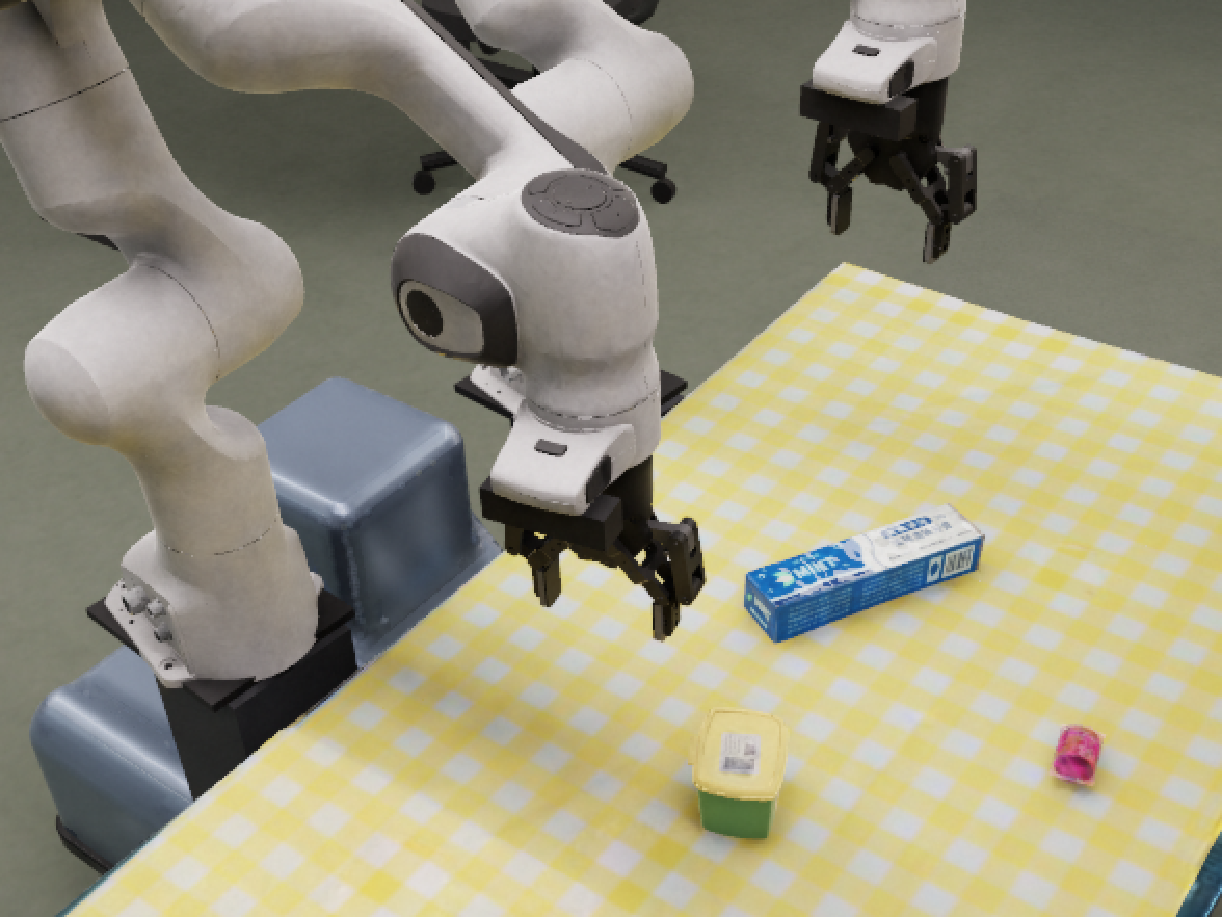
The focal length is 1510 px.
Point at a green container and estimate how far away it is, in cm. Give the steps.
Position in the image: (738, 805)
Edge pixels: (724, 835), (745, 709)
Apparent span = √((745 - 724)² + (835 - 709)²) = 128 px
True span ≈ 10.3 cm
Distance from the camera = focal length × true span / apparent span = 1510 × 10.3 / 128 = 121.5 cm
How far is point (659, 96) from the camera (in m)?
1.46
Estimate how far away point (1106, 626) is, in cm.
137.0
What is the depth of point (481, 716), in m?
1.33
